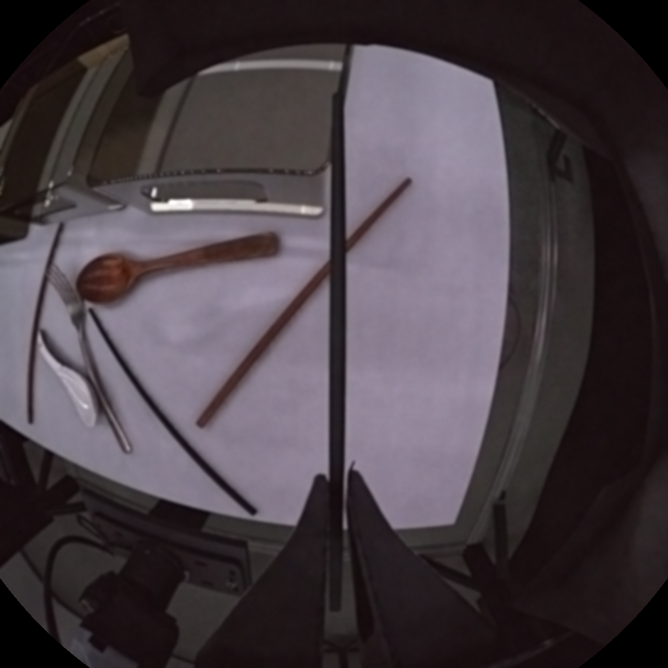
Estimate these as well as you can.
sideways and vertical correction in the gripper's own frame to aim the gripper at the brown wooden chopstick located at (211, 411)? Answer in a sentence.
It's 9.1 cm to the left and 4.3 cm down in the gripper's frame.

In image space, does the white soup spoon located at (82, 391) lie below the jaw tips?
Nope.

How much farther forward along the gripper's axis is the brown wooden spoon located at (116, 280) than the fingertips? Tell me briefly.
Something like 12.8 cm.

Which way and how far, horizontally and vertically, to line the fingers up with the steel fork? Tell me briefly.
Go 23.7 cm to the left and 3.5 cm up.

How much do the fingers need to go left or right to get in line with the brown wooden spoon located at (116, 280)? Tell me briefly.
Looks like 18.2 cm to the left.

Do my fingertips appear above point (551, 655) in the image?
Yep.

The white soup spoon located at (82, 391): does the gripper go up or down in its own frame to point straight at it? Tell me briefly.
It's down in the gripper's frame.

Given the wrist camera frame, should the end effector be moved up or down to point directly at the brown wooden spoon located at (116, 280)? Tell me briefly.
Up, in the camera frame.

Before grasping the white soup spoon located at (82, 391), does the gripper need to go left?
Yep.

